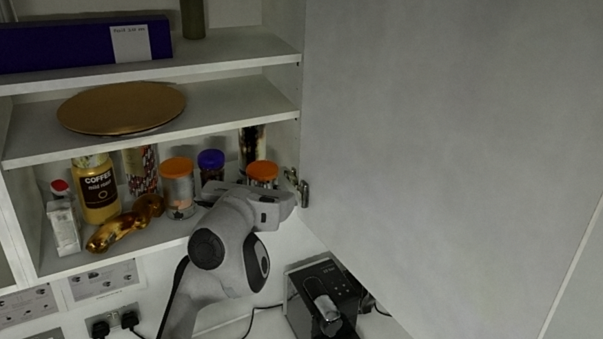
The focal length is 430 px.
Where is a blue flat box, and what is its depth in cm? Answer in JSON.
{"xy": [130, 34], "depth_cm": 78.9}
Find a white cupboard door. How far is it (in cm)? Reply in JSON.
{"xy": [482, 52], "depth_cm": 54.6}
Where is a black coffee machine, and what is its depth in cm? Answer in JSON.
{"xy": [320, 309], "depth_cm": 132.3}
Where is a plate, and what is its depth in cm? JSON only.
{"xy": [141, 108], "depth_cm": 91.7}
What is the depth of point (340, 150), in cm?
86.5
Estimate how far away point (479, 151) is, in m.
0.58
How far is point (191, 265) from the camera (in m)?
0.80
